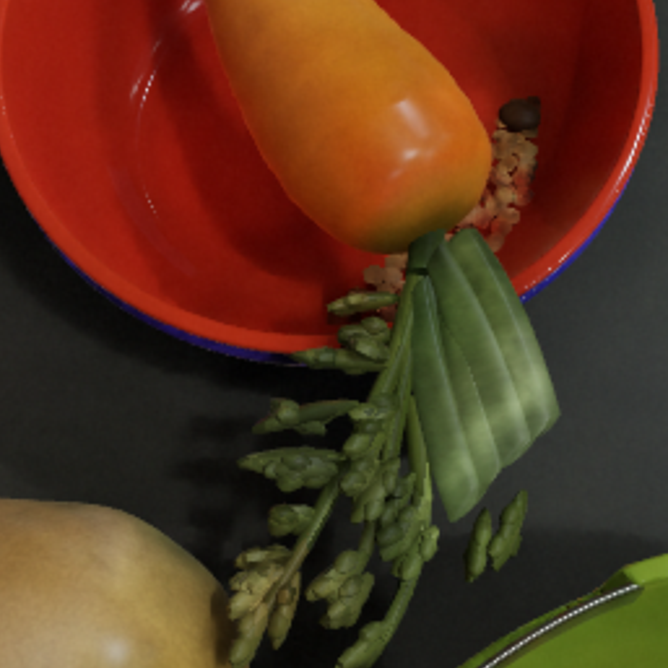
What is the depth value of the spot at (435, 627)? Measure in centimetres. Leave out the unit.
33.2
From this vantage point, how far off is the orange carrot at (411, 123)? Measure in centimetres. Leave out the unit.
28.6
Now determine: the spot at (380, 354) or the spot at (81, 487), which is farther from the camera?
spot at (81, 487)
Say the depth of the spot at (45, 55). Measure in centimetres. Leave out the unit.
34.4
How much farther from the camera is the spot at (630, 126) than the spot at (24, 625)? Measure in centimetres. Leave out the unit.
4.5
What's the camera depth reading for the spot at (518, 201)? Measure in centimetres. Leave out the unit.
35.1
